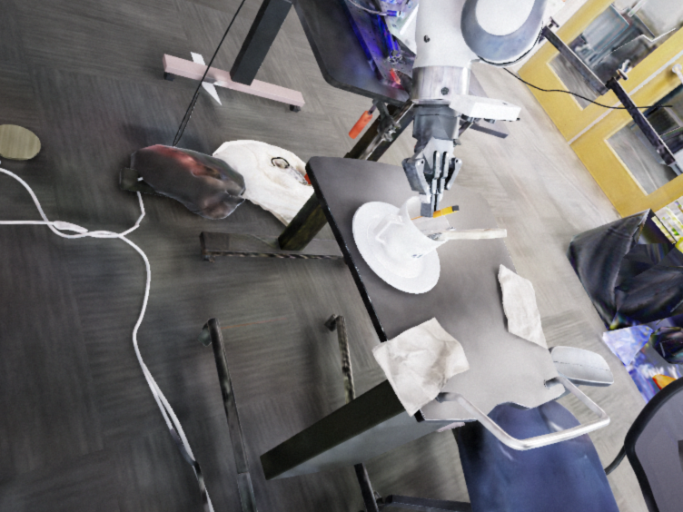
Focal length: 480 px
Query: Which has the larger distance to the camera, the paintbrush at pixel (484, 232) or the wooden disc at pixel (8, 140)?
Result: The wooden disc
Query: Which has the larger distance to the camera, the dark bag at pixel (169, 173) or the beige paper napkin at pixel (429, 354)?
Result: The dark bag
Query: Which has the larger distance to the camera, the point at (163, 255) or the point at (378, 66)?
Result: The point at (163, 255)
Query: Which has the larger distance to the camera, the point at (150, 128) or the point at (263, 477)?
Result: The point at (150, 128)
